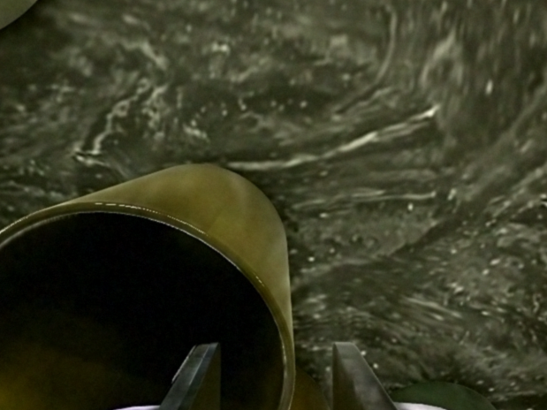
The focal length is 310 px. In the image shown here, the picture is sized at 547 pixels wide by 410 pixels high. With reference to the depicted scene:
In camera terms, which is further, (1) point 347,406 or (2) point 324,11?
(2) point 324,11

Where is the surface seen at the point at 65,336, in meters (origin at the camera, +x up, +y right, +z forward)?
(-0.050, -0.079, 0.120)

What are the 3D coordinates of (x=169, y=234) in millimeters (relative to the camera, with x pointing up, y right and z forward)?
(-15, -53, 160)

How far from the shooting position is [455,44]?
5.52 inches

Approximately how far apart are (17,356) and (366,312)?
15.2 centimetres

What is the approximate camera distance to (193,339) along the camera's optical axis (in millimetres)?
160

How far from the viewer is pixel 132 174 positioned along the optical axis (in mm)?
159

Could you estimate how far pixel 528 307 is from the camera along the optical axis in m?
0.17

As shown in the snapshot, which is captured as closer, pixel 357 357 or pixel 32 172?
pixel 357 357

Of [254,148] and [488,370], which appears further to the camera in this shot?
[488,370]

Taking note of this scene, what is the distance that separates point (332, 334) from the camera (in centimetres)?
17.8

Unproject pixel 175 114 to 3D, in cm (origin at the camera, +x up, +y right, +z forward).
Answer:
(4.4, -4.7, 15.1)

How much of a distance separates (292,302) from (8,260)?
0.13 meters

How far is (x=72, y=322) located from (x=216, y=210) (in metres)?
0.09

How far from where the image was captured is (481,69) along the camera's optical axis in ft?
0.47

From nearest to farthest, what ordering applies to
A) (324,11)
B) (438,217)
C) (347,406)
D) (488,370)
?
(347,406), (324,11), (438,217), (488,370)

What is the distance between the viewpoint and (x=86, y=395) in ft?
0.38

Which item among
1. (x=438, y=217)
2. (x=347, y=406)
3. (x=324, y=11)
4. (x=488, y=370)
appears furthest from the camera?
(x=488, y=370)

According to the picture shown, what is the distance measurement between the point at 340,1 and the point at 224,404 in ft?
0.56

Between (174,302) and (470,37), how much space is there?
19.2 cm

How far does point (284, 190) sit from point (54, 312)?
107 mm

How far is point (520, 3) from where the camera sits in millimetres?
136

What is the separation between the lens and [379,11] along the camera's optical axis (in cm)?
13.8
